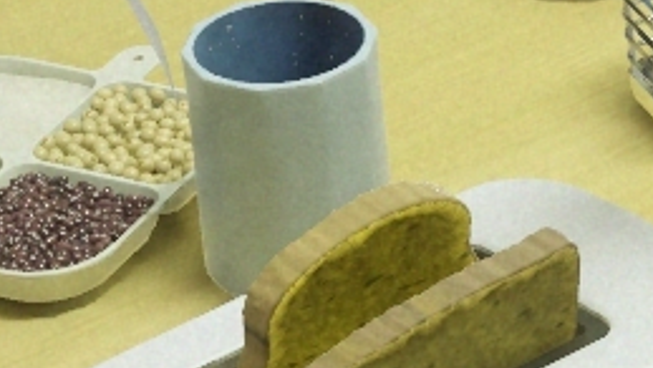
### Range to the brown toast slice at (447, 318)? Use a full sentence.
In camera coordinates, the brown toast slice at (447, 318) has a depth of 1.41 m.

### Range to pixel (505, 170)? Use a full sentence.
In camera coordinates, pixel (505, 170) has a depth of 1.89 m.

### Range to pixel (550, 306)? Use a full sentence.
In camera coordinates, pixel (550, 306) has a depth of 1.44 m.

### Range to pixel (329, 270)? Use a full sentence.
In camera coordinates, pixel (329, 270) has a depth of 1.43 m.

